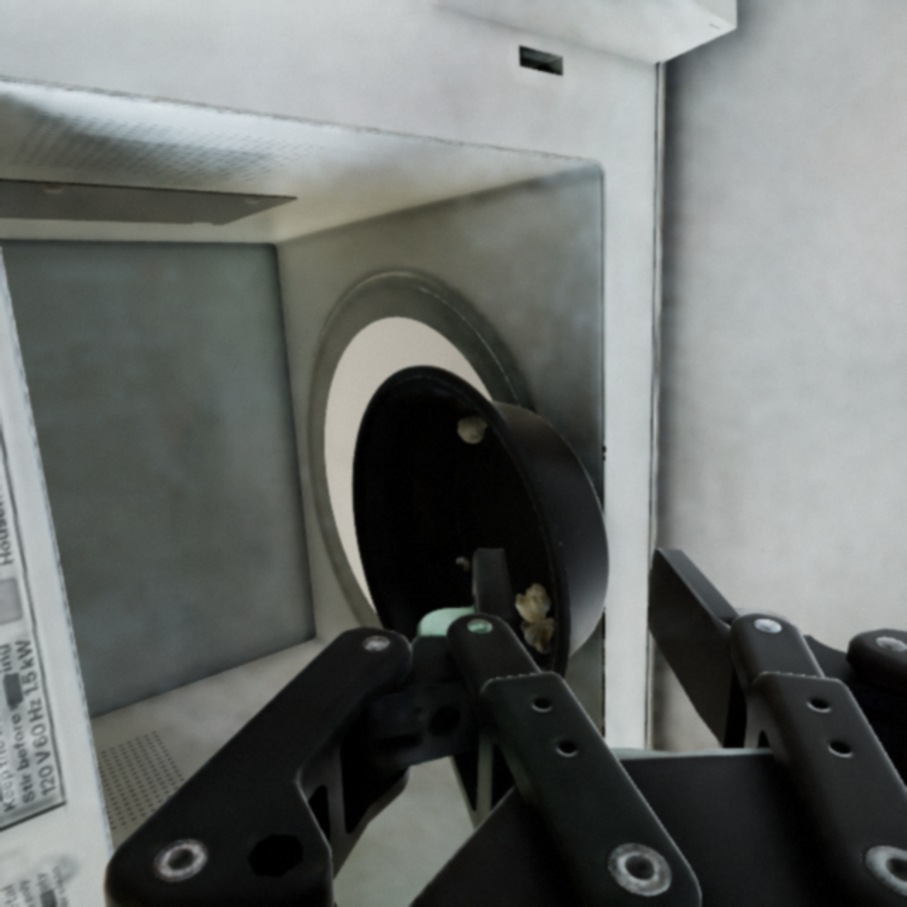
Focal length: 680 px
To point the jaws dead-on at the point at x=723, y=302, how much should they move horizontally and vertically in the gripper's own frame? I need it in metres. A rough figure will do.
0.09 m right, then 0.06 m up.
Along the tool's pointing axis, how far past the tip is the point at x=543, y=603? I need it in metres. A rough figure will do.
0.15 m.
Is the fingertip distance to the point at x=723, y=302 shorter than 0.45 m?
Yes.
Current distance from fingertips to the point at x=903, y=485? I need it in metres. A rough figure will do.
0.17 m.
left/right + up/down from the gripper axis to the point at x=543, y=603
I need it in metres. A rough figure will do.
0.02 m right, then 0.08 m down.
